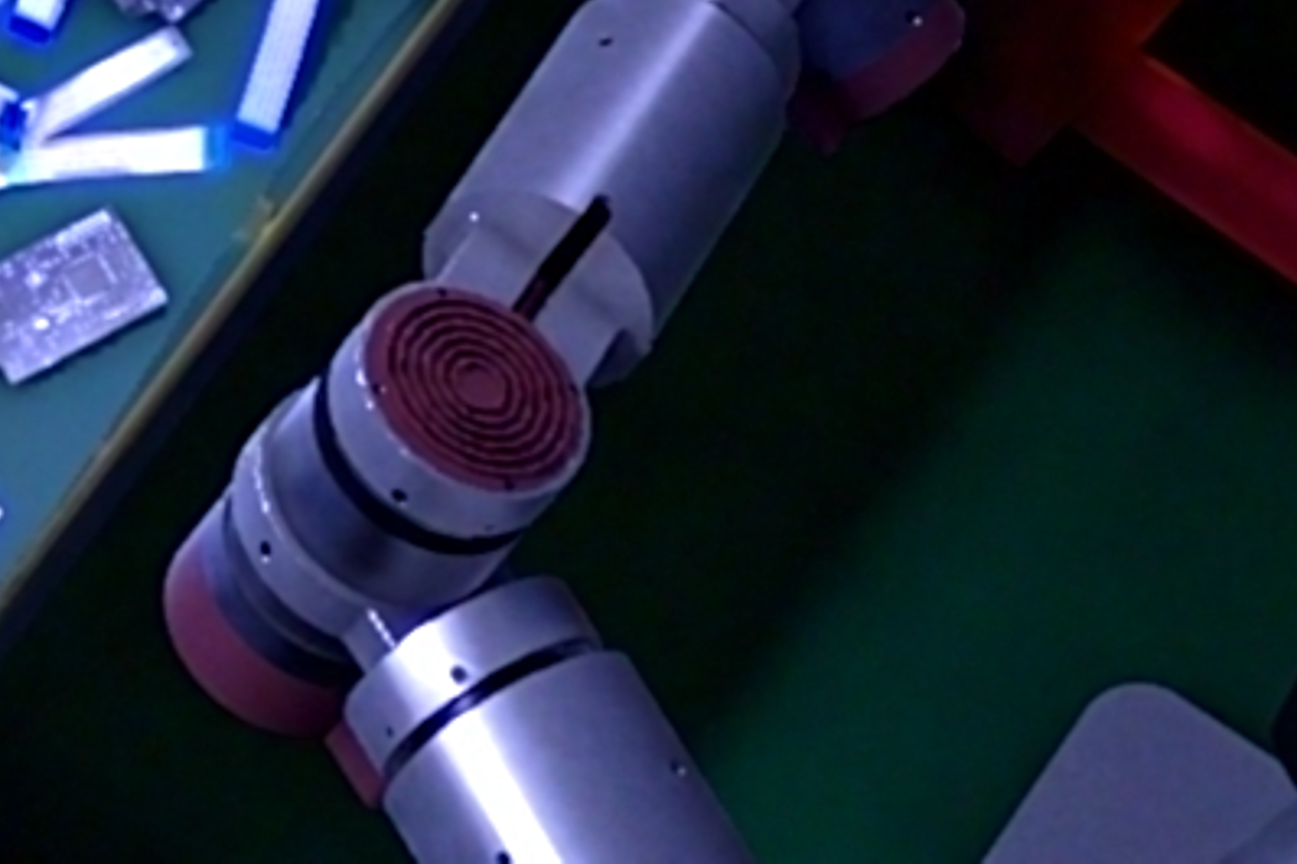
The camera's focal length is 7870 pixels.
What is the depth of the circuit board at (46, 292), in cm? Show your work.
Physical size: about 4.1 cm
Opposite edges: (22, 248), (76, 348)
Size in the image = sqrt((76 - 22)^2 + (348 - 248)^2) = 114 px
Depth = focal length * physical size / size in the image = 7870 * 4.1 / 114 = 283.0 cm
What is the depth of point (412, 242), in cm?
366.5
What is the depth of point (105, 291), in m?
2.733
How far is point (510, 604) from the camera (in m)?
2.239
